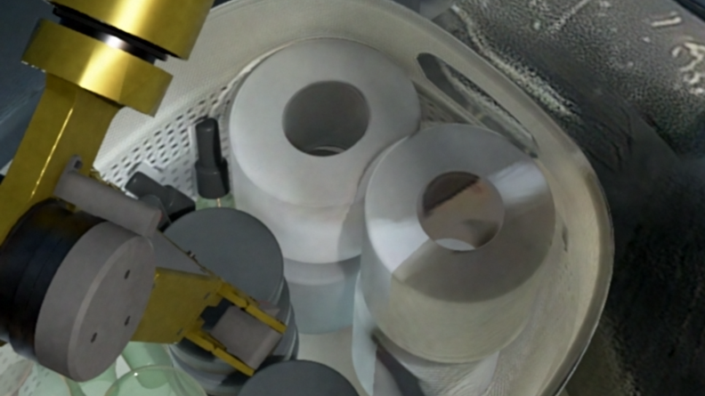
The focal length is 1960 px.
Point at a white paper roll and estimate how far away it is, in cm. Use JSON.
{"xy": [419, 278], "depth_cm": 108.9}
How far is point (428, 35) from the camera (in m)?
1.146
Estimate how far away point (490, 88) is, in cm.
113.8
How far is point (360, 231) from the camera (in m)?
1.181
